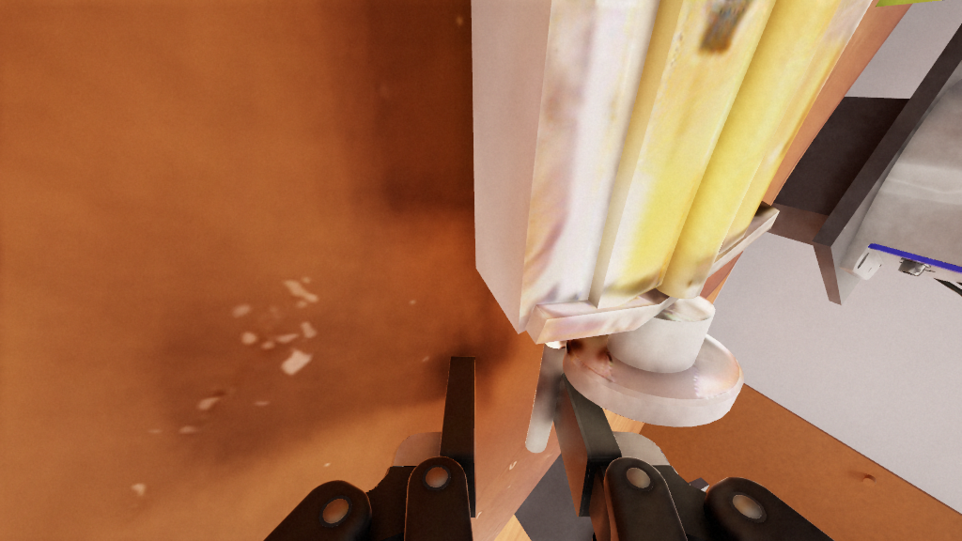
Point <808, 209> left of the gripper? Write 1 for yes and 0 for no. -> 0
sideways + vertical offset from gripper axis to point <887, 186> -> right 0.302 m, then up 0.038 m
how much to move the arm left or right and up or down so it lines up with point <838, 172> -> right 0.321 m, then up 0.042 m
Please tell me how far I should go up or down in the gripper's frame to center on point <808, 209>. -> up 0.008 m
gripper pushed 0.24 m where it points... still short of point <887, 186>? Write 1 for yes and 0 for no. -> 0
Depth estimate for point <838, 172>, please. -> roughly 0.325 m
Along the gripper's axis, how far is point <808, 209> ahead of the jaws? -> roughly 0.236 m
